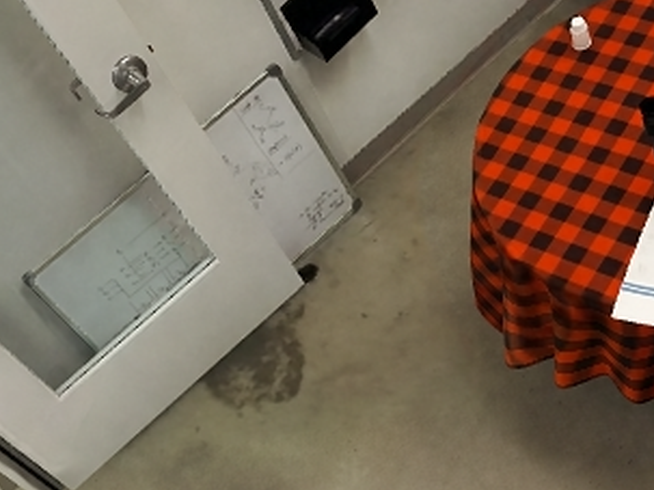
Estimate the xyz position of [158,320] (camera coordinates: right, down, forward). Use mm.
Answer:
(-466, 212, 3183)

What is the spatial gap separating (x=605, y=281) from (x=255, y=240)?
1275 millimetres

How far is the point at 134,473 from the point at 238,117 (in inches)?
41.98

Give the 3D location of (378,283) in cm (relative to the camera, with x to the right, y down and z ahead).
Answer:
(15.6, 11.7, 338.4)

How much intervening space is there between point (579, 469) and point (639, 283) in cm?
78.9

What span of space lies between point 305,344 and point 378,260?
0.342 metres

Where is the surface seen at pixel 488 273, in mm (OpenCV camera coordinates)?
(394, 69, 2743)

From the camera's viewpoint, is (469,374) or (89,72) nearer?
(89,72)

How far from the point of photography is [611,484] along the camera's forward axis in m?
2.758

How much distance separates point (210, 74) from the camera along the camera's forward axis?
3103 mm

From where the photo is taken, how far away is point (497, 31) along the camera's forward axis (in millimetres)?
3711

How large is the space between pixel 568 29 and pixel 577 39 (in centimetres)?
8.4

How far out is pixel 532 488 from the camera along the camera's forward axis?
2.827 metres

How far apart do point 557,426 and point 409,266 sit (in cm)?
72.0

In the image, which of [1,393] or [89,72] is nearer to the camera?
[89,72]

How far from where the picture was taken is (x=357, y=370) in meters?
3.230

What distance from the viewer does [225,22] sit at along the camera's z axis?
3.050 m

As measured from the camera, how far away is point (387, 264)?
341.5cm

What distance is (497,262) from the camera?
2.687m

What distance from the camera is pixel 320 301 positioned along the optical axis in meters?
3.424
